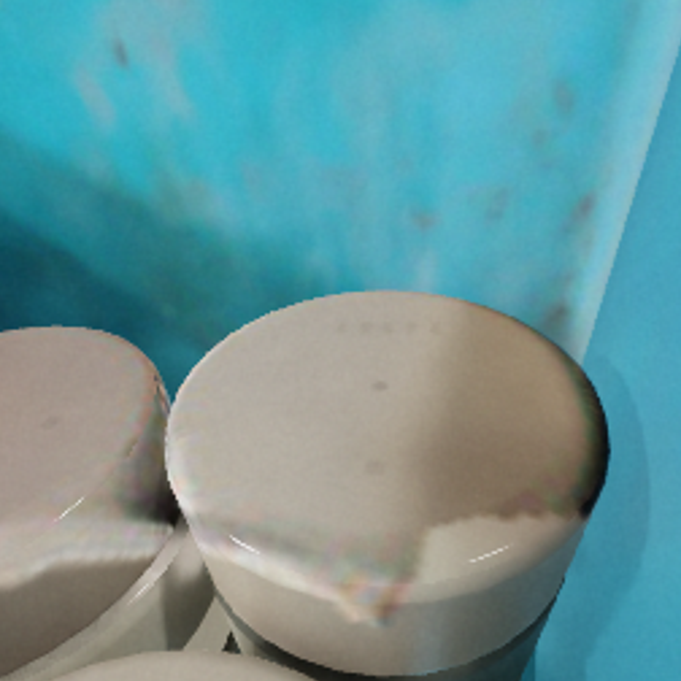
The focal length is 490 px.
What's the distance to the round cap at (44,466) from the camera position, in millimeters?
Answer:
About 102 mm.
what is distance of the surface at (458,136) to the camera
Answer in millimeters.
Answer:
About 159 mm.
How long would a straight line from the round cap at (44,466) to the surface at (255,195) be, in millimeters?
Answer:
About 124 mm.
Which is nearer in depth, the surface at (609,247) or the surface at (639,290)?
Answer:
The surface at (639,290).
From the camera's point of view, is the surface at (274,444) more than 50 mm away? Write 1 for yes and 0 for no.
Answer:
1
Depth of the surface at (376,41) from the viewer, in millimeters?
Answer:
About 154 mm.
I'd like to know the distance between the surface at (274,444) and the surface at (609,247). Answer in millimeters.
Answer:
About 129 mm.
